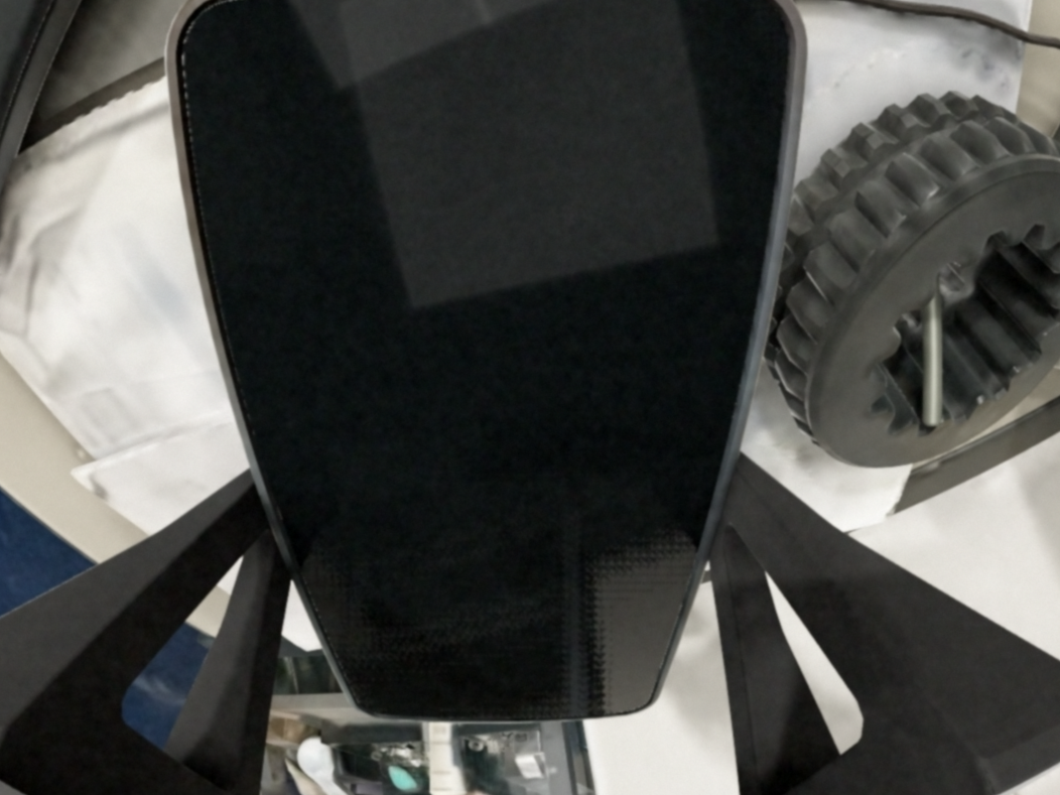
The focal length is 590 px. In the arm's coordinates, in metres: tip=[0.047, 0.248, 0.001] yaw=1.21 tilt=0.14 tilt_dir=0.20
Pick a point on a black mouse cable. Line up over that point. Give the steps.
Black mouse cable: pixel (901, 7)
Spot straight below the gripper: (490, 333)
Offset right in the image ≈ 0.087 m
Offset up in the image ≈ 0.080 m
Image right, in the arm's axes = (cos(yaw), sin(yaw)) = (cos(1.21), sin(1.21)) = (0.353, 0.936)
Image up, in the arm's axes = (-sin(yaw), cos(yaw)) = (-0.936, 0.353)
Move = offset right × image right + offset up × image up = 0.087 × (0.353, 0.936) + 0.080 × (-0.936, 0.353) = (-0.044, 0.110) m
Target = tip + move = (0.047, 0.248) + (-0.044, 0.110) = (0.003, 0.358) m
Distance to move = √((-0.044)² + 0.110²) = 0.118 m
Lined up to begin with (within 0.02 m)? 0.118 ≥ 0.02, so no
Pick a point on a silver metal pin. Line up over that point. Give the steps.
Silver metal pin: pixel (930, 329)
Spot straight below the gripper: (490, 333)
Offset right in the image ≈ 0.107 m
Offset up in the image ≈ 0.009 m
Image right, in the arm's axes = (cos(yaw), sin(yaw)) = (cos(1.21), sin(1.21)) = (0.353, 0.936)
Image up, in the arm's axes = (-sin(yaw), cos(yaw)) = (-0.936, 0.353)
Move = offset right × image right + offset up × image up = 0.107 × (0.353, 0.936) + 0.009 × (-0.936, 0.353) = (0.029, 0.103) m
Target = tip + move = (0.047, 0.248) + (0.029, 0.103) = (0.076, 0.351) m
Distance to move = √(0.029² + 0.103²) = 0.107 m
Lined up to begin with (within 0.02 m)? 0.107 ≥ 0.02, so no
